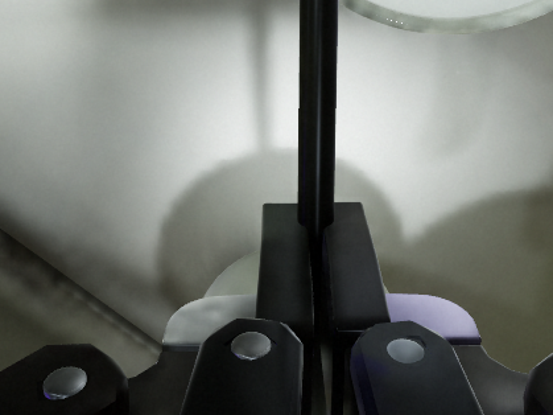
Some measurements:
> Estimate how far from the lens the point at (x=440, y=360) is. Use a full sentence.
The point at (x=440, y=360) appears at a camera distance of 6.8 centimetres.
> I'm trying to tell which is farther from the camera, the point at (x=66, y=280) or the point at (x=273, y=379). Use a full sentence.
In terms of distance to the camera, between the point at (x=66, y=280) and the point at (x=273, y=379) the larger belongs to the point at (x=66, y=280).
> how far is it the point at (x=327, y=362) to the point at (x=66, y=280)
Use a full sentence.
The distance separating the point at (x=327, y=362) and the point at (x=66, y=280) is roughly 16.7 centimetres.
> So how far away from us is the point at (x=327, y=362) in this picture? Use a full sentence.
The range from the camera to the point at (x=327, y=362) is 9.2 centimetres.
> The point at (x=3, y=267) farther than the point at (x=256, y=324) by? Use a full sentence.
With the point at (x=256, y=324) set to zero depth, the point at (x=3, y=267) sits at 15.4 centimetres.
